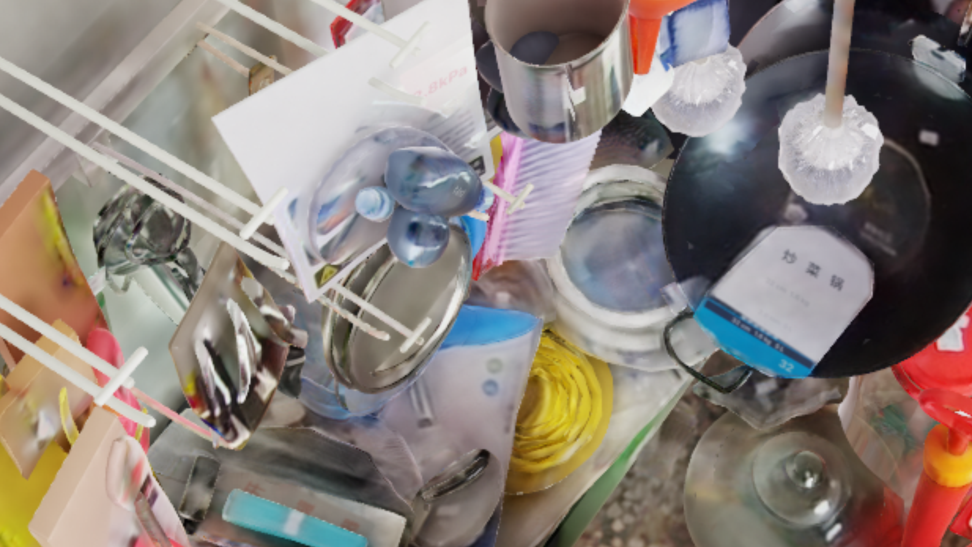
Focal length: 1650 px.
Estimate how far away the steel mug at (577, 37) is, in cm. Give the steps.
Physical size ≈ 7.4 cm
Endpoints: (498, 61), (628, 23)
Apparent size = sqrt((628 - 498)^2 + (61 - 23)^2) = 135 px
Distance = focal length * physical size / apparent size = 1650 * 7.4 / 135 = 90.4 cm
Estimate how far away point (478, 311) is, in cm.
159.9
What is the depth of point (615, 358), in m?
1.636
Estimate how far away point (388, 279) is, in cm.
131.6
